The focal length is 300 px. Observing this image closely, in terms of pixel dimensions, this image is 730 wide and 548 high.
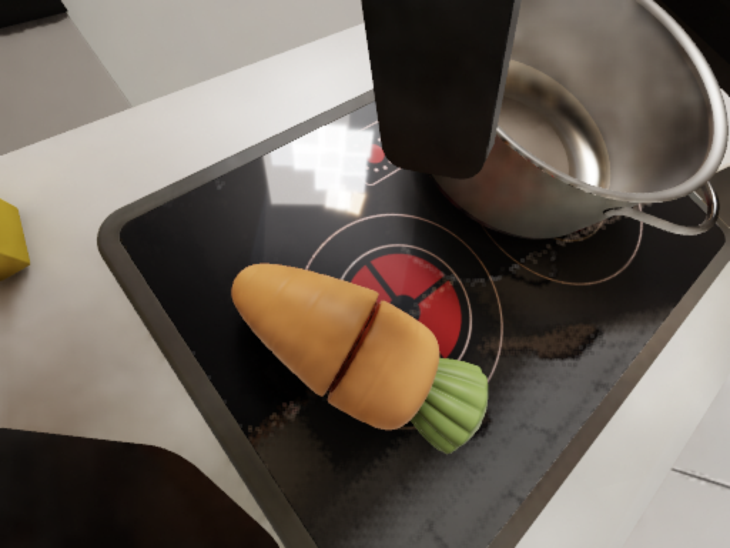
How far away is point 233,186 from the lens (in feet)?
0.42

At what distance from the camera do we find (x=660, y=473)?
130 millimetres

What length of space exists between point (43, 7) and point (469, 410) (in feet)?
1.49

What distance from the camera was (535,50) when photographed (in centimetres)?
16.3

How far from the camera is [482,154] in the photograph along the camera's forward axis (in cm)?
5.5

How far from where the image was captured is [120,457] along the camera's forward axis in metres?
0.03

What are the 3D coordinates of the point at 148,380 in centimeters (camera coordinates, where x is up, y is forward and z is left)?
(-3.8, 10.6, 7.8)

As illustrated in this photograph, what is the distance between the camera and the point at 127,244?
0.12m

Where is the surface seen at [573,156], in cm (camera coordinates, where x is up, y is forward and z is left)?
(6.7, 16.9, -11.9)

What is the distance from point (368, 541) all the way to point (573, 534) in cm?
8.3

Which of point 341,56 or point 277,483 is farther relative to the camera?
point 341,56

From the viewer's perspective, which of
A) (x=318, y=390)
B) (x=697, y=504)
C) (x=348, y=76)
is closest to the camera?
(x=318, y=390)

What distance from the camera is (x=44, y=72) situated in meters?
0.26

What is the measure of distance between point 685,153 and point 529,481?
0.484 ft

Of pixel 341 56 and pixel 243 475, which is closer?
pixel 243 475

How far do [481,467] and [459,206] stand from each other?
10.7 cm

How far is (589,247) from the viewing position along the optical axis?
0.504 feet
